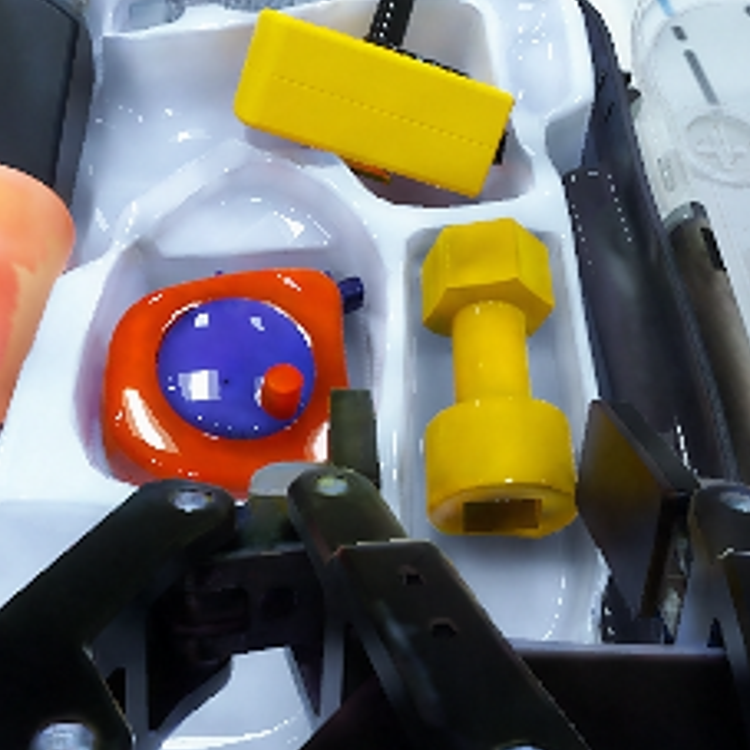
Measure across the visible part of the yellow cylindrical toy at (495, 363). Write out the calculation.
Physical size ≈ 6.8 cm
Edge pixels: (488, 221), (504, 535)
Size in the image = sqrt((504 - 488)^2 + (535 - 221)^2) = 314 px
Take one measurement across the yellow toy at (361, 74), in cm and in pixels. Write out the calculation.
Physical size ≈ 6.3 cm
Edge pixels: (251, 38), (505, 123)
Size in the image = sqrt((505 - 251)^2 + (123 - 38)^2) = 268 px
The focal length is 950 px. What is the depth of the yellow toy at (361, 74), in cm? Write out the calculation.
Distance from the camera = focal length * physical size / size in the image = 950 * 6.3 / 268 = 22.3 cm
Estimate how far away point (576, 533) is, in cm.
18.8
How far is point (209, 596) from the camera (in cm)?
12.2
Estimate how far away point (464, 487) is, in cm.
17.5
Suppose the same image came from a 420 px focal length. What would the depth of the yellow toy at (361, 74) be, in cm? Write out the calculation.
Distance from the camera = focal length * physical size / size in the image = 420 * 6.3 / 268 = 9.9 cm
